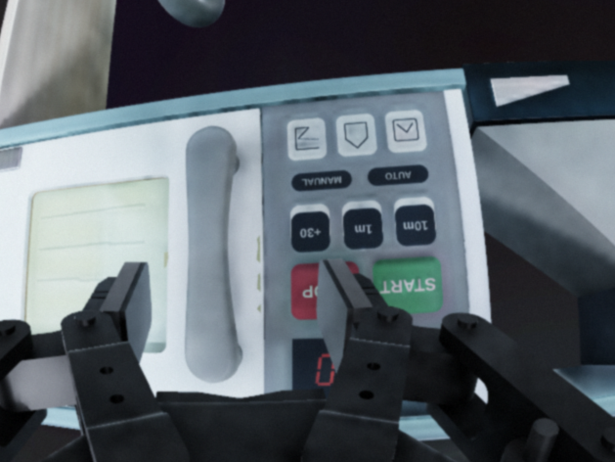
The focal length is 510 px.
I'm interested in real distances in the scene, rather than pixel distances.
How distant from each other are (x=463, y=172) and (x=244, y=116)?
96 millimetres

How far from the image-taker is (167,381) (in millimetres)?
199

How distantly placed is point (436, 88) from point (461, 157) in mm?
33

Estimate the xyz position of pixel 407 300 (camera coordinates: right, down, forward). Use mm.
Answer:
(39, 27, 195)

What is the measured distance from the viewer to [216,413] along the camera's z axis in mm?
83

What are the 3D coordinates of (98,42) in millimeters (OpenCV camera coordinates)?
(-159, -148, 355)

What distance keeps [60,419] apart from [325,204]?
0.148 m

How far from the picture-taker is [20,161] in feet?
0.748

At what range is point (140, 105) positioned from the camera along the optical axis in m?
0.224

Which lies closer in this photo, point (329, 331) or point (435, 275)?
point (329, 331)

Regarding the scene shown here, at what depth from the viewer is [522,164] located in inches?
8.15

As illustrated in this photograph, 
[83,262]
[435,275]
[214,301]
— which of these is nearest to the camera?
[214,301]

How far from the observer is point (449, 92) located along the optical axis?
0.682 ft

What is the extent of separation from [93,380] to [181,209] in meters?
0.140

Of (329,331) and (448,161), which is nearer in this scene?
(329,331)

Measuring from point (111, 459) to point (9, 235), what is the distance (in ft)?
0.674

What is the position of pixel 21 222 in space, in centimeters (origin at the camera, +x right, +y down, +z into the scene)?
(-13.9, -0.3, 22.2)

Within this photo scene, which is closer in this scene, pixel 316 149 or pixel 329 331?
pixel 329 331

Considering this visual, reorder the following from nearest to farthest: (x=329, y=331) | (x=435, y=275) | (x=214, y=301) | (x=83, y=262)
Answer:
(x=329, y=331)
(x=214, y=301)
(x=435, y=275)
(x=83, y=262)

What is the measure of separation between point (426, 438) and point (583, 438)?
0.371ft

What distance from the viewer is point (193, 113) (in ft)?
0.726

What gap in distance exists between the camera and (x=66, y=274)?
0.715 feet

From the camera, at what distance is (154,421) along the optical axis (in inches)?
2.63
